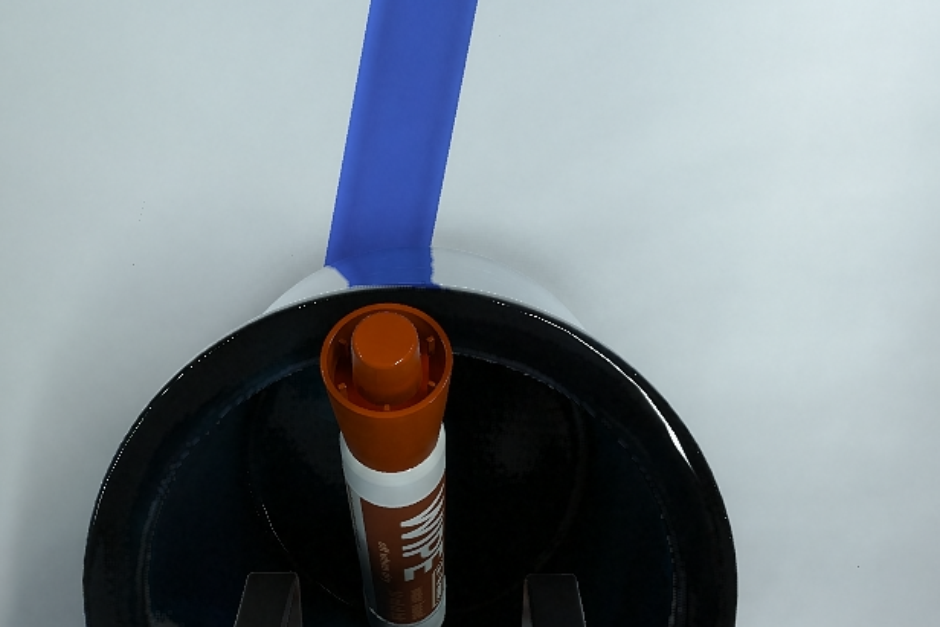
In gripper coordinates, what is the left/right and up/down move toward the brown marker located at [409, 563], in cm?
left: 0.2 centimetres and down: 1.8 centimetres
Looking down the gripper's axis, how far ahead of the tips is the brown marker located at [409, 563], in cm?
~3.7 centimetres
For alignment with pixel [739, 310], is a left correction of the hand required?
no
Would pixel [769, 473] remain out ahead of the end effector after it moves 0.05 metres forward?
yes
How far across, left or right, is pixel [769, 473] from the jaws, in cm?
right: 8.4 centimetres
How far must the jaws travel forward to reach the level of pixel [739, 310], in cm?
~10.9 centimetres
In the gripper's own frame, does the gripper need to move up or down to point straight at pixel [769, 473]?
down
